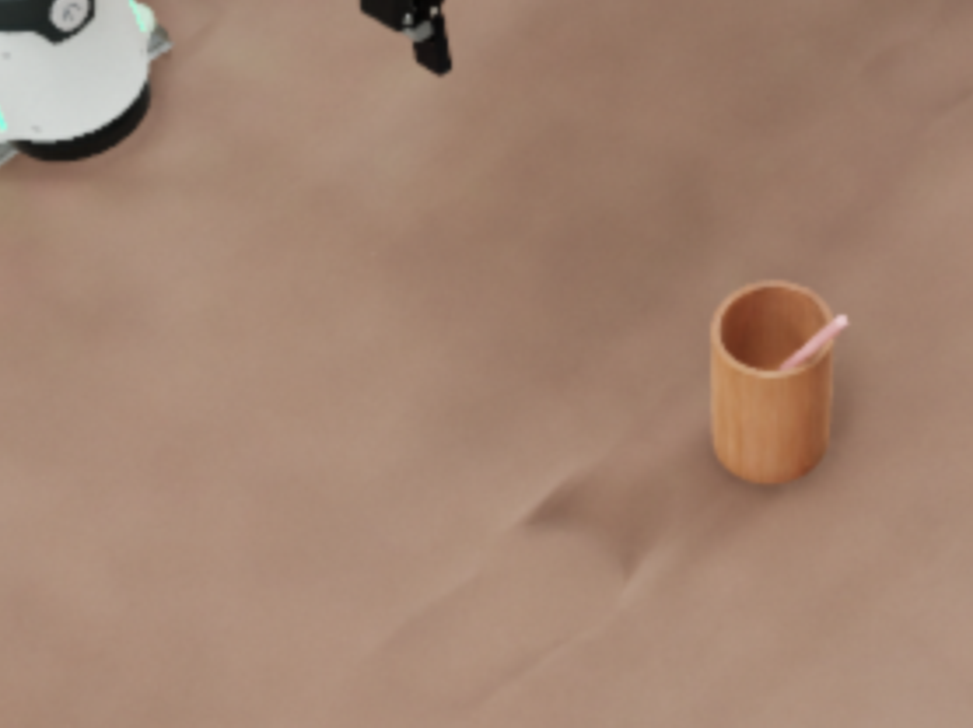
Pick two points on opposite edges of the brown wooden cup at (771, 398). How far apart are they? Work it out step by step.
Actual size ≈ 14.3 cm
Edges: (771, 280), (771, 482)
Apparent size = 482 - 280 = 202 px
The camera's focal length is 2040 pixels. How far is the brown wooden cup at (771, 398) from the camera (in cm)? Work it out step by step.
Distance = focal length · actual size / apparent size = 2040 · 14.3 / 202 = 144.4 cm
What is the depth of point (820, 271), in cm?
152.6
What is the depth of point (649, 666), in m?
1.379
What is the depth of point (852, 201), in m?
1.555
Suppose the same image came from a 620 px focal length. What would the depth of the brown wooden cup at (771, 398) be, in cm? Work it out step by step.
Distance = focal length · actual size / apparent size = 620 · 14.3 / 202 = 43.9 cm
